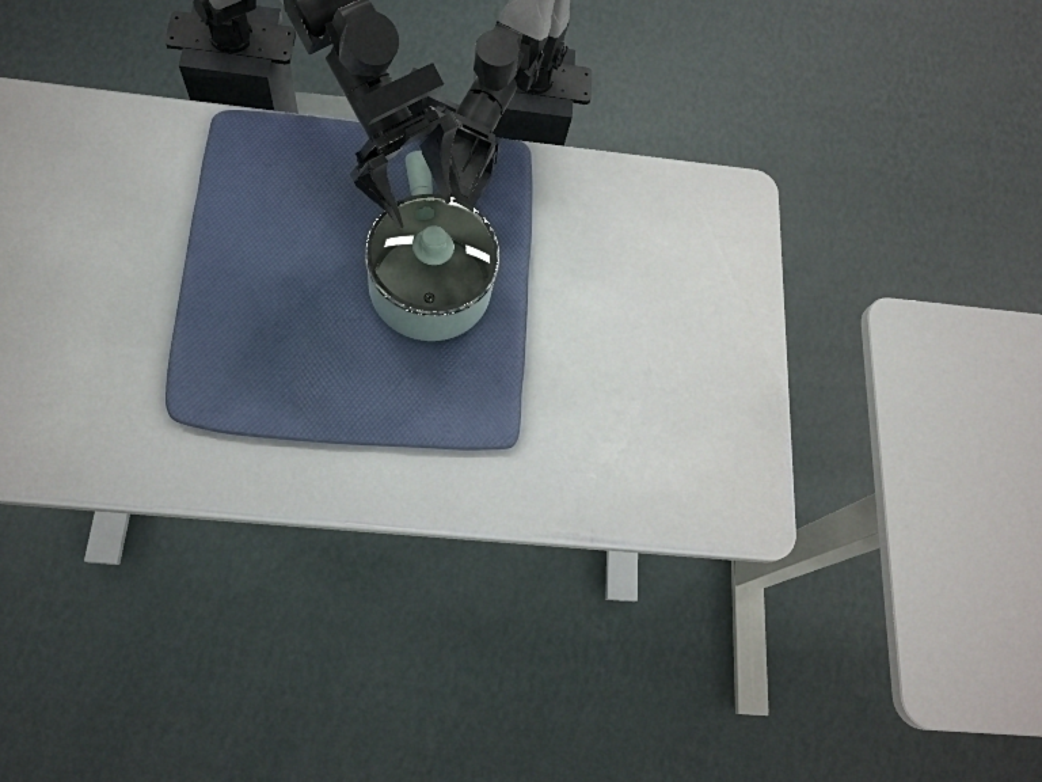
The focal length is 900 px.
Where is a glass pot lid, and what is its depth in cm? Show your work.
Pixel: (437, 232)
Endpoints: (365, 253), (498, 253)
Size in pixels = 498 − 365 = 133 px
Real size ≈ 16.8 cm
Distance from the camera = focal length × real size / size in pixels = 900 × 16.8 / 133 = 113.7 cm
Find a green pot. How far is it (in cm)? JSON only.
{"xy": [392, 315], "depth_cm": 115.6}
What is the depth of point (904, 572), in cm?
119.2
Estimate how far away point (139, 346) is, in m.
1.163
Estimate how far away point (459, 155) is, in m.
1.193
